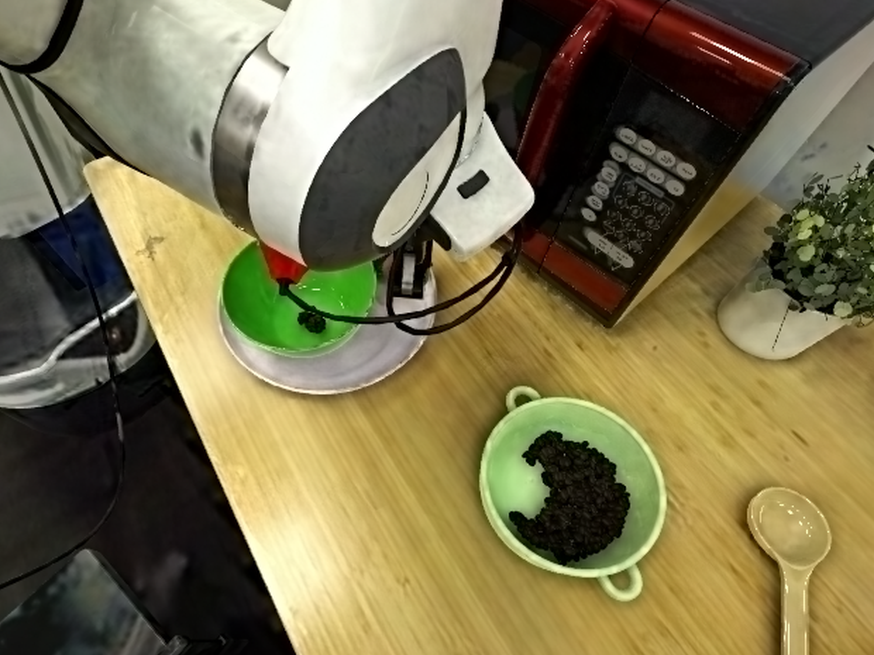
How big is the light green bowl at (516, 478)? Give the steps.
Real span ≈ 15.5 cm
Opposite edges: (483, 450), (662, 525)
Span in pixels = sqrt((662 - 483)^2 + (525 - 450)^2) = 194 px
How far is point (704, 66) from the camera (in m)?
0.32
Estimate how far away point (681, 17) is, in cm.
32.4
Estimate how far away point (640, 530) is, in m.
0.42
